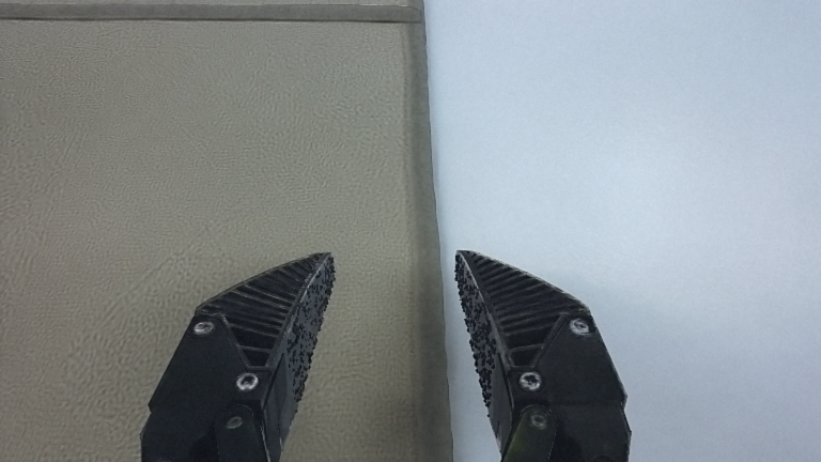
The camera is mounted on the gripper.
**Question:** What lateral and vertical jog brings the TCP onto the line toward point (495, 42)? Reply in plain English.
**Answer:** 6 centimetres to the right and 4 centimetres up in the gripper's own frame.

**Question:** Give the fingertip-relative position of point (87, 259), gripper frame. Reply in plain English.
**Answer:** 13 centimetres to the left, 2 centimetres down and 4 centimetres forward, gripper frame.

**Question:** Sideways move to line up with point (221, 80), please. Tell me briefly.
**Answer:** 10 centimetres to the left or so.

**Question:** In the gripper's camera frame: up or down to point at point (221, 80)? Answer in a sentence.
**Answer:** Nudge it up.

**Question:** the depth at point (221, 80)? Answer in a sentence.
**Answer:** I'd say 30 centimetres.

**Question:** How far forward along the tool axis does point (495, 42) sit relative to the gripper's fingertips? Answer in a sentence.
**Answer:** I'd say 17 centimetres.

